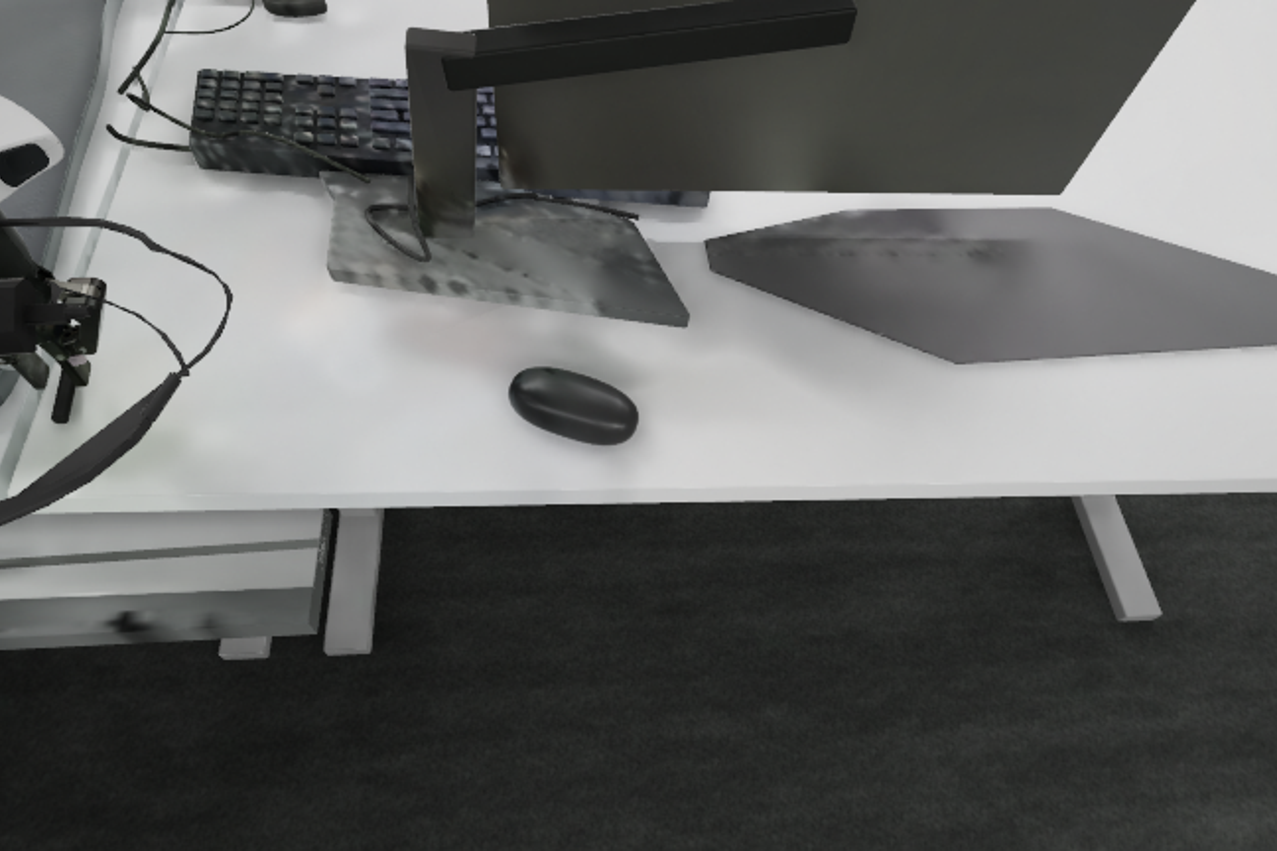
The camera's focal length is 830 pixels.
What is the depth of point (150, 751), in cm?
124.6
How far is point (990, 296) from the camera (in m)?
0.791
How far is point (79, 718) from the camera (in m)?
1.262
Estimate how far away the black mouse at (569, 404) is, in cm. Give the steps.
True size ≈ 10.7 cm
Opposite edges: (510, 385), (636, 427)
Size in the image = sqrt((636 - 510)^2 + (427 - 385)^2) = 133 px
Distance = focal length * true size / size in the image = 830 * 10.7 / 133 = 66.8 cm
